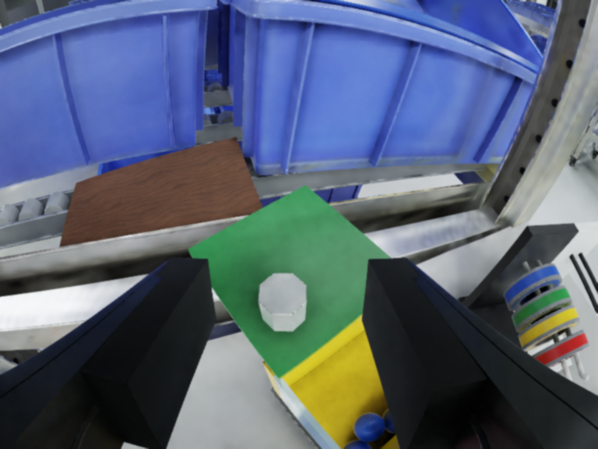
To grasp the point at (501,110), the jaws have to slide right.
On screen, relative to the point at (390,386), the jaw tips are higher.
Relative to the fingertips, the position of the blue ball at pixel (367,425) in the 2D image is lower.
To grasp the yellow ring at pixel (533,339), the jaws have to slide right.
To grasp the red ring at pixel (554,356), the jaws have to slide right.
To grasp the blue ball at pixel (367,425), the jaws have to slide right.
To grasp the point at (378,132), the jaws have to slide right.
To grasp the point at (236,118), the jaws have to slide left.
